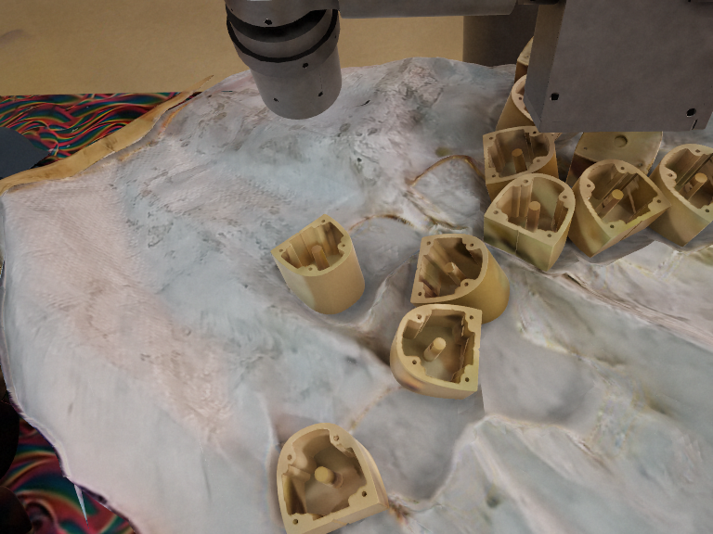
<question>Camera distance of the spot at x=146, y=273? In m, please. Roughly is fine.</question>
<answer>0.37</answer>
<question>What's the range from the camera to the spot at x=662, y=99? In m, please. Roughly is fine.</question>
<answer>0.25</answer>
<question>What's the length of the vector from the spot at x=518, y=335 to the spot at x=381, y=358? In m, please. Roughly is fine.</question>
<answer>0.09</answer>
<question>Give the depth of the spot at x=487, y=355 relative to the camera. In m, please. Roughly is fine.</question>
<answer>0.31</answer>
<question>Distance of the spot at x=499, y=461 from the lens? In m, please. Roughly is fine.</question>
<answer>0.27</answer>
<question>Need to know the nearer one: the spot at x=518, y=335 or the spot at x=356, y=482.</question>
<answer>spot at x=356, y=482</answer>
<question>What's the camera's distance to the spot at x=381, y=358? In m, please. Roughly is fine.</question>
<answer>0.31</answer>
